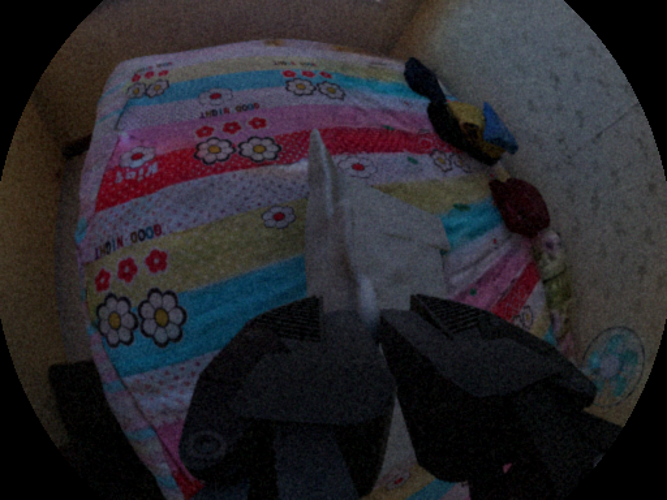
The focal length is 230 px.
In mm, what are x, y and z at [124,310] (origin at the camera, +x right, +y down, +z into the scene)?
(-321, 93, 250)

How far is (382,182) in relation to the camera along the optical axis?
511 mm

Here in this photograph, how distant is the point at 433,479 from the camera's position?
311 mm

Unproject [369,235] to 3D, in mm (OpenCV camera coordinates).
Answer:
(67, -28, 434)

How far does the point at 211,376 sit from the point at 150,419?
38.1 cm

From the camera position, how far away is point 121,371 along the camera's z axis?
0.214 meters

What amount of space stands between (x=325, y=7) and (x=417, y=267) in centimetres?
131.0

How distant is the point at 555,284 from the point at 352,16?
1.641m

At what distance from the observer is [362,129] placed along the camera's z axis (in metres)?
0.580

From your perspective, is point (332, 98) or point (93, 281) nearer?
point (93, 281)

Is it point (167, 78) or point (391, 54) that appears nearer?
point (167, 78)

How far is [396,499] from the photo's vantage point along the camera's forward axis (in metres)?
0.283

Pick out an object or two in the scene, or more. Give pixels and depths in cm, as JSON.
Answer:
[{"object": "folded dark red garment", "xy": [520, 202], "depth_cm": 60.7}, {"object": "folded navy garment", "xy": [413, 76], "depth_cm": 79.2}, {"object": "folded blue garment", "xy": [493, 128], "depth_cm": 58.4}, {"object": "folded mustard garment", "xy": [464, 115], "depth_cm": 61.8}, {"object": "green floral pillow", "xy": [549, 261], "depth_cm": 67.6}]

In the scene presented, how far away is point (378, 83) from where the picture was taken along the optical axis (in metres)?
0.737

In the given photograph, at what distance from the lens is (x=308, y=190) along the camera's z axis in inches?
17.38

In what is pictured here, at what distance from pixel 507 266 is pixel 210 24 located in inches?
61.81

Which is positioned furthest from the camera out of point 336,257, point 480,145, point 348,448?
point 480,145

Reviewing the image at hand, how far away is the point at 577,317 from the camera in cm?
67.7
